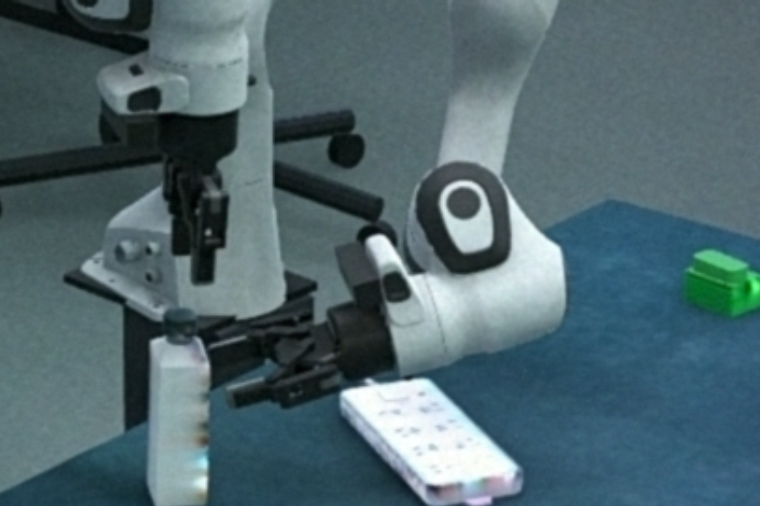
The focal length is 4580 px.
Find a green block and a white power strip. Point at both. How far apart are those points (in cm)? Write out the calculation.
Green block: at (704, 288), depth ≈ 471.4 cm
White power strip: at (452, 469), depth ≈ 430.2 cm
Difference across the image ≈ 32.9 cm
Depth difference = 471.4 − 430.2 = 41.2 cm
Distance = √(difference across the image² + depth difference²) = √(32.9² + 41.2²) = 52.7 cm
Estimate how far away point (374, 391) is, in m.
4.460
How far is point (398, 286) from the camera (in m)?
4.213
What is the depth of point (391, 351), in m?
4.236
